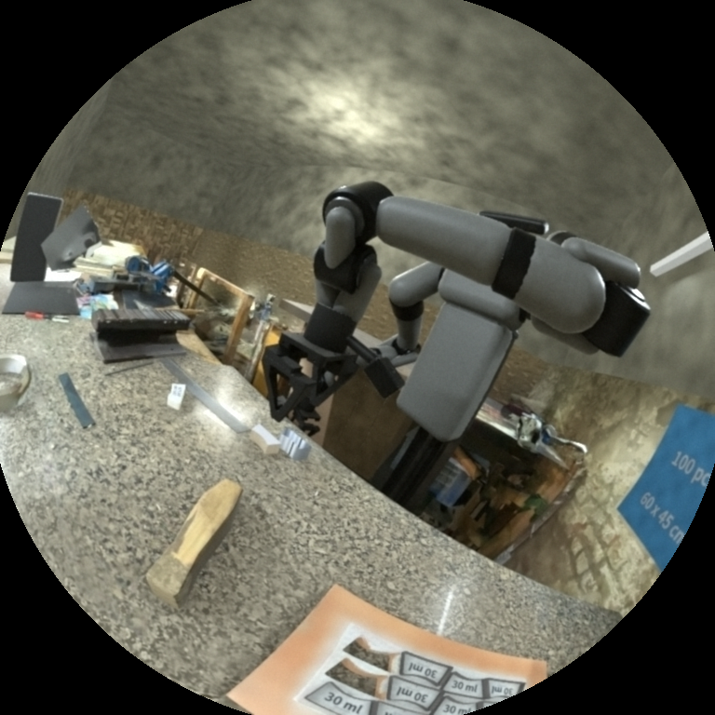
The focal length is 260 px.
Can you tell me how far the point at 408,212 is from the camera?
196 mm

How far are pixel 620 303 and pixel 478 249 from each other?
0.473 feet

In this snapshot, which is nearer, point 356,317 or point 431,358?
point 356,317

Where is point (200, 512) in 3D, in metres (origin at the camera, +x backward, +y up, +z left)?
(-0.151, -0.123, 0.124)

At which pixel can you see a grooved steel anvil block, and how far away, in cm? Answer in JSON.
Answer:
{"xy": [128, 344], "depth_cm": 34.2}

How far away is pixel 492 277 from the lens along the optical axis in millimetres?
186

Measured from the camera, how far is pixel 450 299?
0.526m

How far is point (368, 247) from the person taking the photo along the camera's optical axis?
0.245m

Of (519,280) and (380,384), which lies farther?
(380,384)

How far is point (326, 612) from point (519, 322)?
55.4 cm

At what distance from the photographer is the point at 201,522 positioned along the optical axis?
14.3 centimetres

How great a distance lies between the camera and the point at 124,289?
57.8cm

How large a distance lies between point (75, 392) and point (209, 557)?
0.935 feet

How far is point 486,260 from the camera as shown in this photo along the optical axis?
176 mm

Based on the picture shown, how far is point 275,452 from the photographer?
330 millimetres

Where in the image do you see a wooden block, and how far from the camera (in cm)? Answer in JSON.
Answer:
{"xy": [200, 535], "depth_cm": 13.2}

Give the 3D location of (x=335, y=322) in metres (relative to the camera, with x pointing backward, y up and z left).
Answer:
(-0.283, 0.039, 0.024)

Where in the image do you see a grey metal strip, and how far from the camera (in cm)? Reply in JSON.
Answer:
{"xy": [231, 423], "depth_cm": 34.1}

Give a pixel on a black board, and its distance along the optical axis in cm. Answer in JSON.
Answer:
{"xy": [71, 309], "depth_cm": 31.6}

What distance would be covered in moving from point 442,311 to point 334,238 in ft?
1.297

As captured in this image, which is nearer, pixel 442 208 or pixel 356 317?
pixel 442 208
